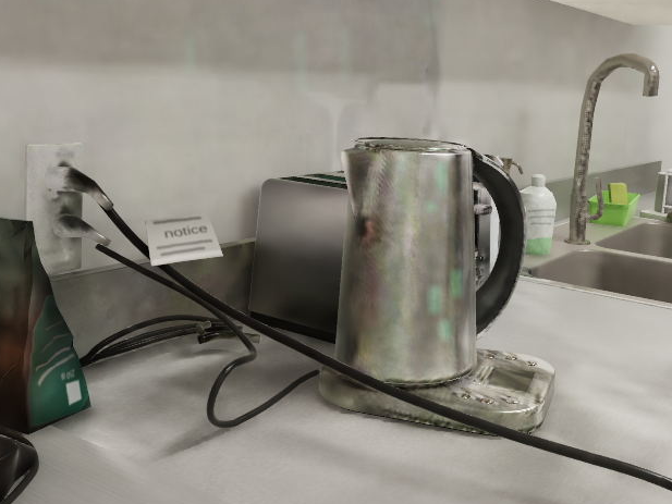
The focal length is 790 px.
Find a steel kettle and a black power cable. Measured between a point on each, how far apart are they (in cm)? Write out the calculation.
Steel kettle: pixel (399, 223), depth ~ 72.7 cm
Black power cable: pixel (285, 340), depth ~ 68.9 cm
Offset in the image plane ~ 14.0 cm
Depth offset = 72.7 - 68.9 = 3.8 cm
Total distance = sqrt(offset in the image plane**2 + depth offset**2) = sqrt(14.0**2 + 3.8**2) = 14.5 cm
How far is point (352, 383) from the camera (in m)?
0.755
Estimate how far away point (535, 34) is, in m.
1.678
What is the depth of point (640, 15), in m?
1.942
